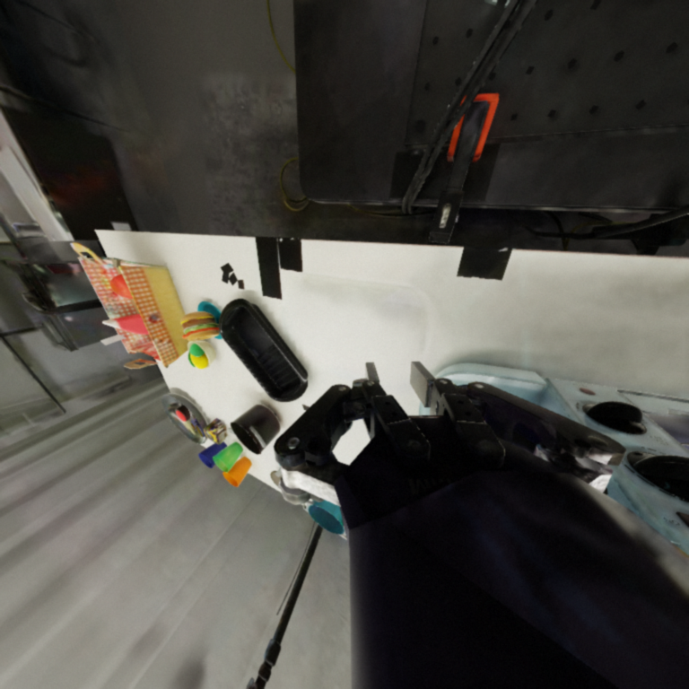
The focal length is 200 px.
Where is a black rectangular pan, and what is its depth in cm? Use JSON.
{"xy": [261, 361], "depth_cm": 50.1}
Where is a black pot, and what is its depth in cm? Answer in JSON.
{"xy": [257, 437], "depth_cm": 48.2}
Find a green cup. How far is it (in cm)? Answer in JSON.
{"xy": [236, 449], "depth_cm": 75.1}
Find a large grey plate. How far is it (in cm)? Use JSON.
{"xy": [169, 400], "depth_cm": 85.4}
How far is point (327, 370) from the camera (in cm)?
42.3
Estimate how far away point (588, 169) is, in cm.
17.1
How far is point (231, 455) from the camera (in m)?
0.728
